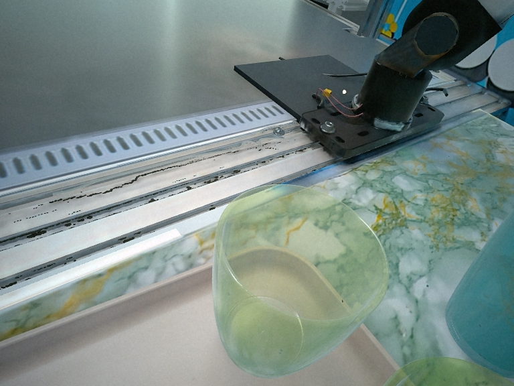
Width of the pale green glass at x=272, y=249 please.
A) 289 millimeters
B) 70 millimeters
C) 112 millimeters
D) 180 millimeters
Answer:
B) 70 millimeters
